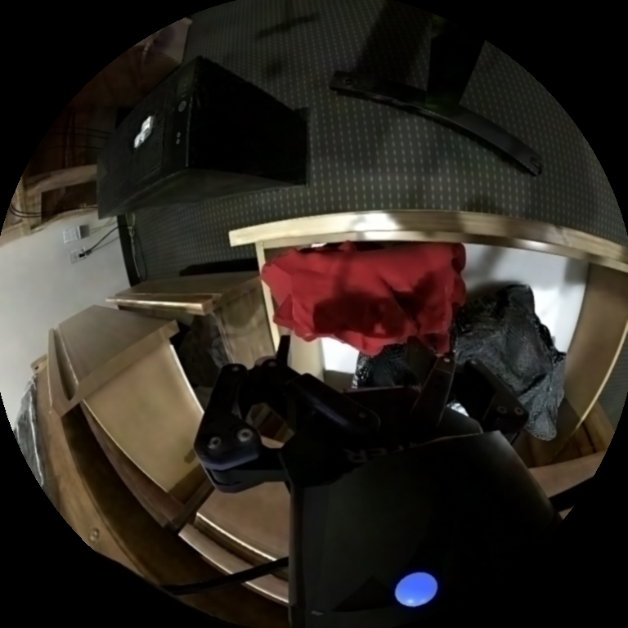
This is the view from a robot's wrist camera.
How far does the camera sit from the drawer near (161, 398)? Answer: 0.242 metres
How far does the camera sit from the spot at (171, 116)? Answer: 0.212 metres
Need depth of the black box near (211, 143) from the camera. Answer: 0.265 metres
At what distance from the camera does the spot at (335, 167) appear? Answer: 0.577 metres
